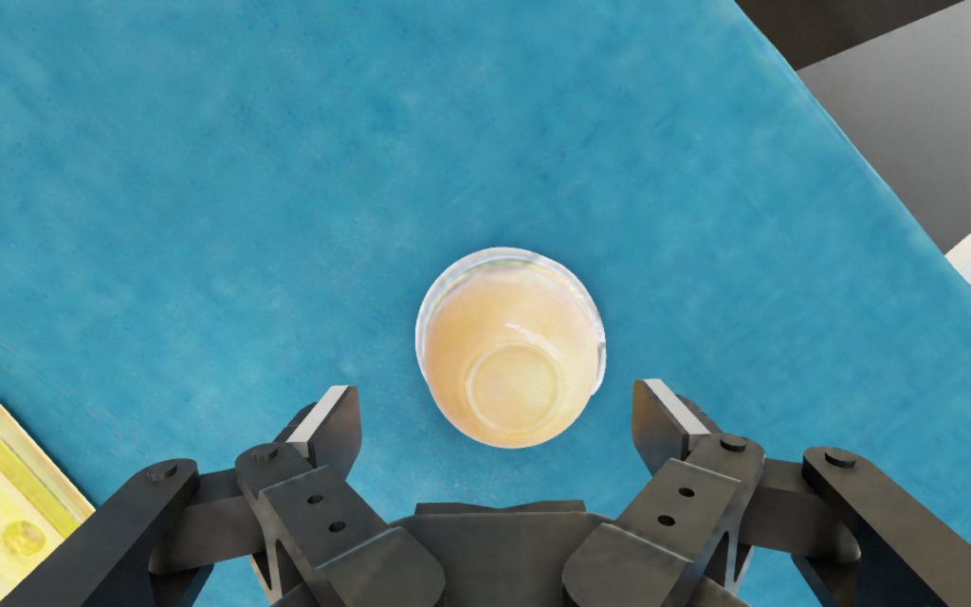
In the wrist camera view, aligning the jaws with the cup takes a move of 0.5 cm right and 1.8 cm up.
Ignoring sideways offset, the cup is ahead of the fingertips along the tool axis by 2.0 cm.
To be aimed dead at the surface at (931, 417), I should move in my camera view down.
Along the gripper's pointing direction, the surface at (931, 417) lies ahead of the fingertips by 7.6 cm.
To line the gripper up with the surface at (290, 178), it should move 9.1 cm left and 7.3 cm up.
